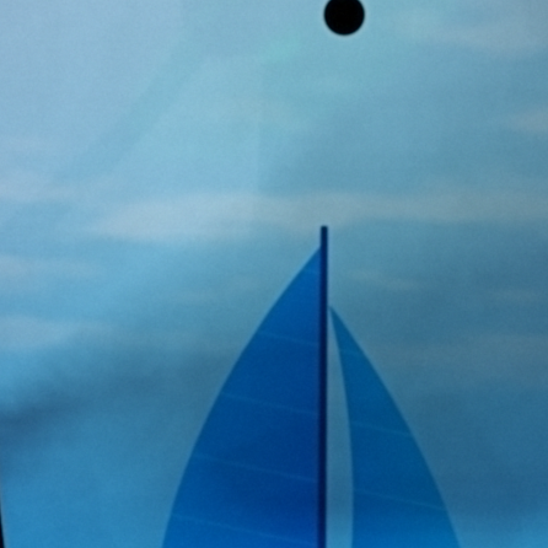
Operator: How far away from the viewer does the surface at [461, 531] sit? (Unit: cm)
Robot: 11.5 centimetres
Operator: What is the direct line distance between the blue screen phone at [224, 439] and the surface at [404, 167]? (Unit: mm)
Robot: 33 millimetres
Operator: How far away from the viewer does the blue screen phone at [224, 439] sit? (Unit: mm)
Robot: 113 millimetres
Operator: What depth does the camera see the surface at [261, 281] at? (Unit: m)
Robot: 0.108 metres
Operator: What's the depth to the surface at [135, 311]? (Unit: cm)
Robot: 10.9 centimetres
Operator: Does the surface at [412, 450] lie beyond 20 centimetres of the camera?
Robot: no
